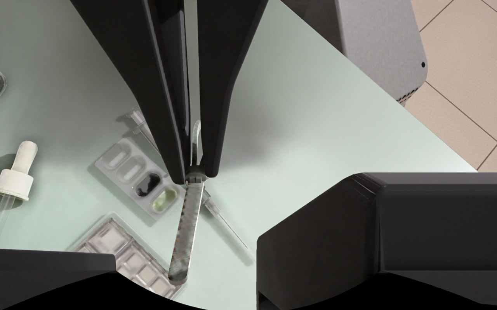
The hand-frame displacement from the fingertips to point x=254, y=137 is 1.8cm right, 0.9cm up and 25.3cm forward.
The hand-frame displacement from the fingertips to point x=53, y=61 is 14.5cm left, 7.1cm up and 26.3cm forward.
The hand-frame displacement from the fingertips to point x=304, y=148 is 6.0cm right, 0.0cm up and 25.4cm forward.
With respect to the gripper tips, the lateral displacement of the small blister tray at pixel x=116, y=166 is 8.4cm left.
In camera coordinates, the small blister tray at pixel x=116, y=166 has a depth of 31.5cm.
